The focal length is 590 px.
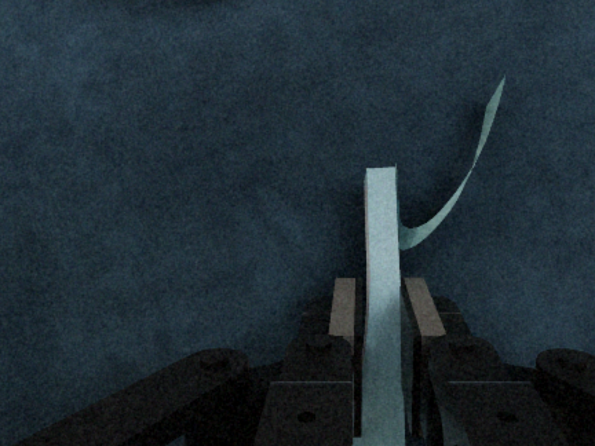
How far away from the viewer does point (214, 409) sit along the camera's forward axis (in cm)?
9.8

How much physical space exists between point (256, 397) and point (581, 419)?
0.179 ft

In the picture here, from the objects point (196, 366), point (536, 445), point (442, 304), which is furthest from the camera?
point (442, 304)

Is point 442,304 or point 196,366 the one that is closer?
point 196,366

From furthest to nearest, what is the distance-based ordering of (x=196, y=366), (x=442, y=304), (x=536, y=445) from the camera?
(x=442, y=304) > (x=196, y=366) > (x=536, y=445)

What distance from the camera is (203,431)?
0.10 metres

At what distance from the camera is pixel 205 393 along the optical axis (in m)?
0.10

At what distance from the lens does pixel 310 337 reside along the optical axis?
11.0 centimetres

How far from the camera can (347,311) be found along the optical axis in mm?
128

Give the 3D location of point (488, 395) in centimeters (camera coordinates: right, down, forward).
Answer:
(2.7, 2.4, 8.2)

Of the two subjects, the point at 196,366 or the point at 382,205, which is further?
the point at 382,205

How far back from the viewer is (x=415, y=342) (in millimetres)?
115

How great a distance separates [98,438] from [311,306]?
65 mm

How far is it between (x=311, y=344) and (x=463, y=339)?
2.8cm

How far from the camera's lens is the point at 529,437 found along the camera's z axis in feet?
0.24

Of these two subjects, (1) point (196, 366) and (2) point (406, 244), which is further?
(2) point (406, 244)

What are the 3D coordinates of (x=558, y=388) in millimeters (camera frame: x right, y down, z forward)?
(43, 27, 96)

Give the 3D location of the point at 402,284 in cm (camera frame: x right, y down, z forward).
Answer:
(2.6, 1.5, 14.3)

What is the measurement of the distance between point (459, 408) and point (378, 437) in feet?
0.21

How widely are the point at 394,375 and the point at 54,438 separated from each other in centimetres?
7.8

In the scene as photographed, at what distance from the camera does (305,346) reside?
0.11 metres

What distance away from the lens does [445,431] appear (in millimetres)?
90

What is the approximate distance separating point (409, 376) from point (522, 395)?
0.04 m
